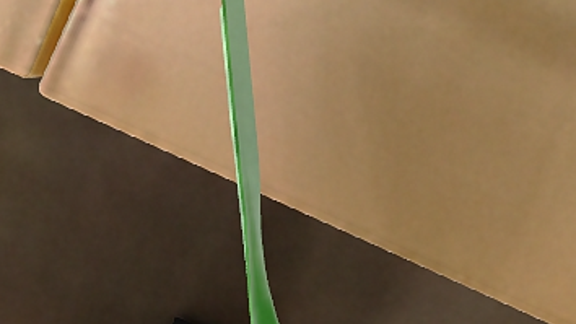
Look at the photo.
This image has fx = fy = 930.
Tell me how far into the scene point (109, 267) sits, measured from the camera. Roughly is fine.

1.2 metres

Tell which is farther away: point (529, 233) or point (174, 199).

Point (174, 199)

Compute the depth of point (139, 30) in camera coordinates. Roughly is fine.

0.4 metres

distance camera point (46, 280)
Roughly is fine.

1.2 metres

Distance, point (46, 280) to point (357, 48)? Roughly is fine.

0.9 metres

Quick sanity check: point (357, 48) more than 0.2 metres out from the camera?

Yes

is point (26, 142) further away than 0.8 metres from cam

Yes

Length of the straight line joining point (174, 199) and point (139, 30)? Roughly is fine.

0.8 metres

